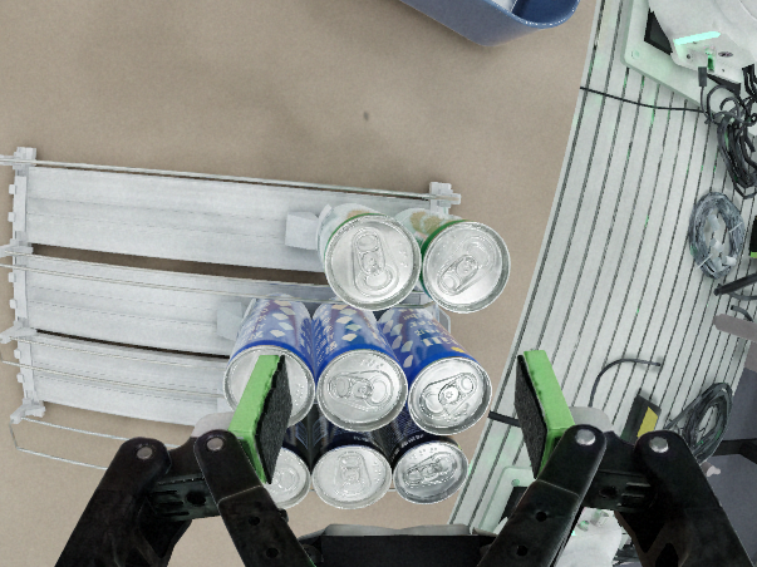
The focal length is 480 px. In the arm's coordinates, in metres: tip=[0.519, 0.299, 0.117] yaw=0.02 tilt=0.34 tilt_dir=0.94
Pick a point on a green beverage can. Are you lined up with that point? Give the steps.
Green beverage can: pixel (460, 270)
Going straight down, the gripper lands at: (363, 293)
Error right in the picture ~ 0.055 m
Error up in the picture ~ 0.011 m
Picture right, in the arm's axes = (cos(yaw), sin(yaw)) = (cos(0.02), sin(0.02)) = (1.000, 0.020)
Picture up, in the arm's axes = (-sin(yaw), cos(yaw)) = (-0.020, 1.000)
Move = error right * picture right + error up * picture up = 0.055 * (1.000, 0.020) + 0.011 * (-0.020, 1.000) = (0.055, 0.012) m
Goal = tip + move = (0.519, 0.299) + (0.055, 0.012) = (0.574, 0.311) m
Distance to move = sqrt(0.055**2 + 0.012**2) = 0.056 m
Lined up (within 0.02 m)? 0.056 >= 0.02, so no
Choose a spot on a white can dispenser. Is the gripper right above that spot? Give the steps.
White can dispenser: pixel (165, 384)
Going straight down, the gripper lands at: (363, 293)
Error right in the picture ~ -0.161 m
Error up in the picture ~ -0.106 m
Picture right, in the arm's axes = (cos(yaw), sin(yaw)) = (cos(0.02), sin(0.02)) = (1.000, 0.020)
Picture up, in the arm's axes = (-sin(yaw), cos(yaw)) = (-0.020, 1.000)
Move = error right * picture right + error up * picture up = -0.161 * (1.000, 0.020) + (-0.106) * (-0.020, 1.000) = (-0.159, -0.109) m
Goal = tip + move = (0.519, 0.299) + (-0.159, -0.109) = (0.360, 0.190) m
Distance to move = sqrt((-0.159)**2 + (-0.109)**2) = 0.193 m
Lined up (within 0.02 m)? 0.193 >= 0.02, so no
